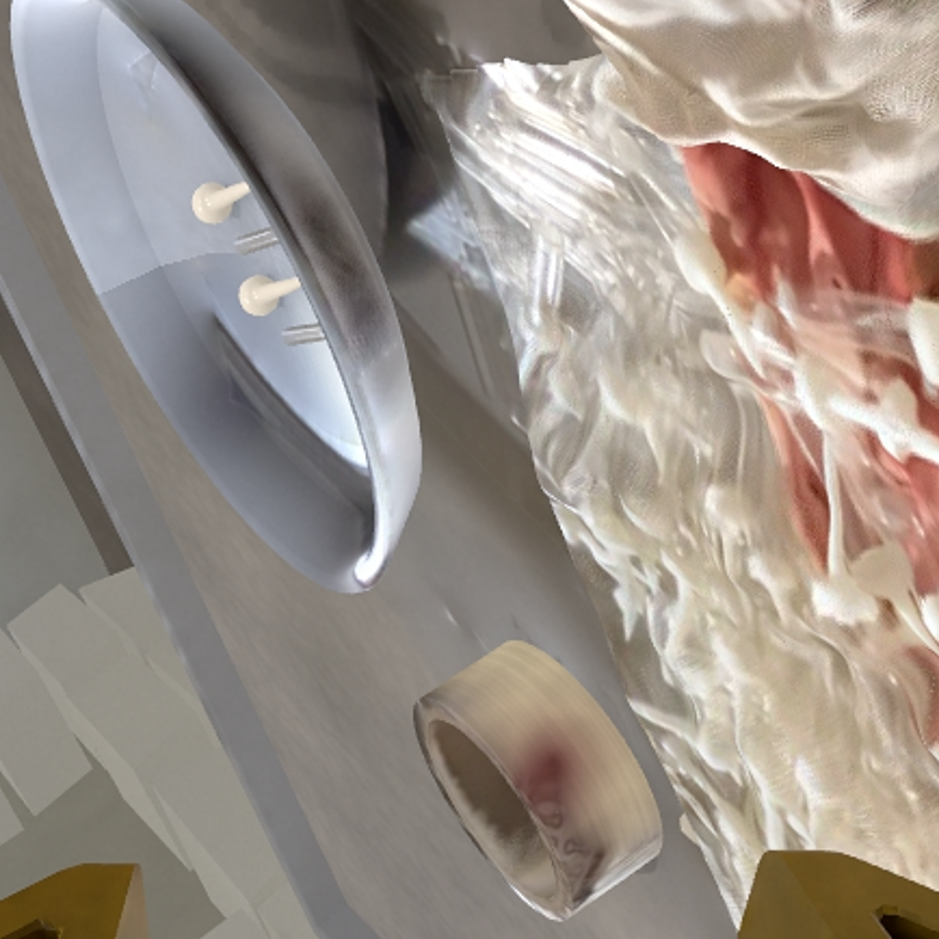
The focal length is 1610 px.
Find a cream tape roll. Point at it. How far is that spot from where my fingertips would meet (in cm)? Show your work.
Where the fingertips would meet: pixel (452, 916), depth: about 11.5 cm
Cream tape roll: pixel (570, 782), depth: about 55.7 cm
Forward = object depth - fingertip depth = 55.7 - 11.5 = 44.2 cm
Right of the fingertips: about 8.5 cm
Down from the fingertips: about 7.6 cm
Straight-line distance = sqrt(forward^2 + right^2 + down^2) = sqrt(44.2^2 + 8.5^2 + 7.6^2) = 45.6 cm
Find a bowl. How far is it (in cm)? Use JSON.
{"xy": [163, 94], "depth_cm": 63.0}
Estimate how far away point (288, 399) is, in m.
0.680
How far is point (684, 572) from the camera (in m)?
0.416
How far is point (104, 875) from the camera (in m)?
0.107
